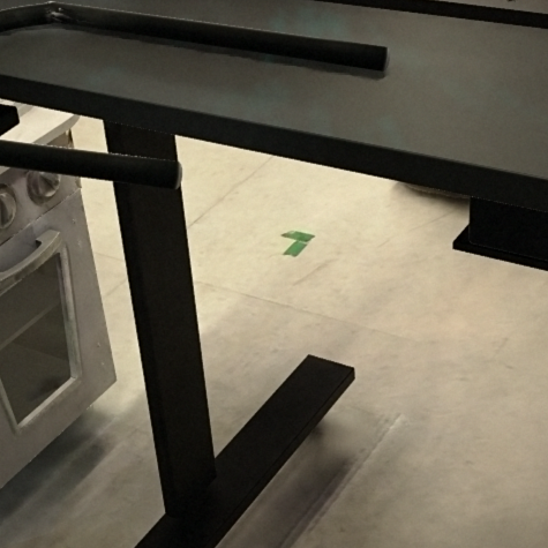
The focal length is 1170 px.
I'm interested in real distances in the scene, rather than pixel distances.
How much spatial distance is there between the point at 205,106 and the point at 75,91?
0.08 meters

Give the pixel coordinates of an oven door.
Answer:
(57,360)

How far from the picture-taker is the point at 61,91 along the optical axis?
0.64m

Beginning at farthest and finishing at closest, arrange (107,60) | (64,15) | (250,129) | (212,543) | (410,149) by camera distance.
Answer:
(212,543)
(64,15)
(107,60)
(250,129)
(410,149)

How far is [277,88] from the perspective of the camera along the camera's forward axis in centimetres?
60.7

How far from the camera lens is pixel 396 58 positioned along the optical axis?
628mm

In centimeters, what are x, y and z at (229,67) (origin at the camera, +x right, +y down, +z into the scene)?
(-2.4, -11.1, 63.5)

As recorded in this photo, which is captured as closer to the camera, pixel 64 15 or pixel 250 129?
pixel 250 129

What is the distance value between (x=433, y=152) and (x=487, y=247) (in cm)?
26.8

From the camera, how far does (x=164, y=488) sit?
1.25 m

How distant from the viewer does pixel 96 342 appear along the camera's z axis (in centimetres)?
149.2

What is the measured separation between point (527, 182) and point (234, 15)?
0.26 metres

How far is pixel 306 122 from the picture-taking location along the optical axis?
1.870 feet

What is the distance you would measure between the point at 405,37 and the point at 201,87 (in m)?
0.12

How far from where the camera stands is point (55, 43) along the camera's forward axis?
68.7 centimetres

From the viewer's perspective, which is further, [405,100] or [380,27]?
[380,27]

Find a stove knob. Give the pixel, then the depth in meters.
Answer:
(4, 214), 1.273 meters

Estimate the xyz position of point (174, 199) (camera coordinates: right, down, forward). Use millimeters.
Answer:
(-95, -71, 1115)

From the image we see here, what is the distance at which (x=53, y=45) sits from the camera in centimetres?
68.4
